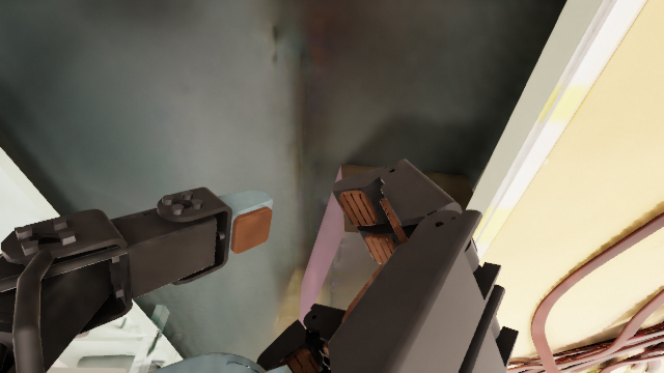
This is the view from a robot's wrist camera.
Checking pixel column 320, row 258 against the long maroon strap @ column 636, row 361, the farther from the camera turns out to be pixel column 320, row 258.
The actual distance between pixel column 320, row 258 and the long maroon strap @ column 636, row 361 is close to 97 centimeters.
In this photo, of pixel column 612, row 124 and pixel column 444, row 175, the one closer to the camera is pixel column 612, row 124.
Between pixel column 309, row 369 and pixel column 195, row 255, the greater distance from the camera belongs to pixel column 309, row 369.
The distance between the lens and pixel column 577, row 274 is 30 centimeters.
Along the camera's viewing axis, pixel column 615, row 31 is 16 centimeters out.
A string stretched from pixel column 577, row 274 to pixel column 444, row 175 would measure 92 centimeters.
